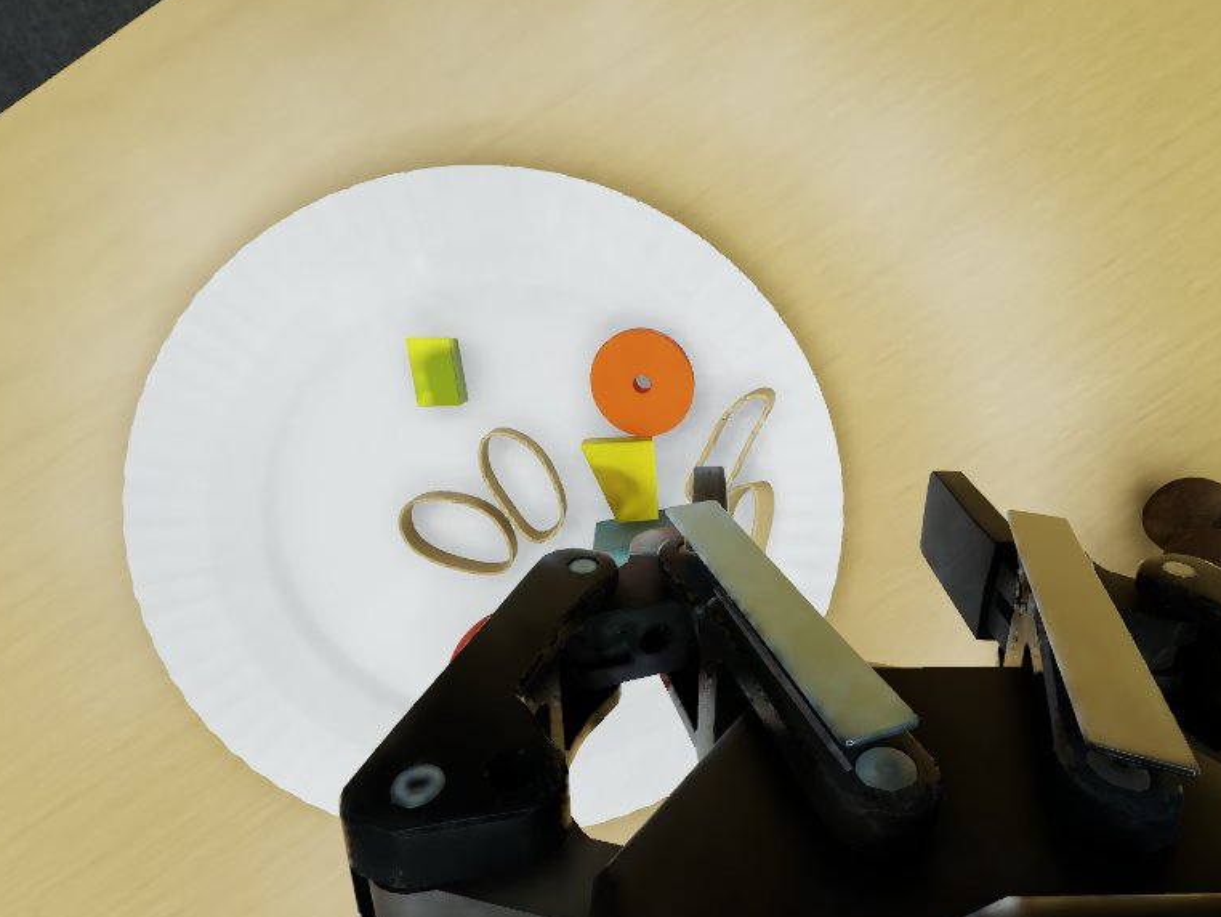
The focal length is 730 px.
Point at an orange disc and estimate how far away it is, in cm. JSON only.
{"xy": [612, 388], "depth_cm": 23.8}
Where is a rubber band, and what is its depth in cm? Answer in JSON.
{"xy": [491, 476], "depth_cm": 24.4}
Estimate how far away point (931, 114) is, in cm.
24.8
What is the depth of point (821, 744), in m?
0.078
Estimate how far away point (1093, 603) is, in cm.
9.8
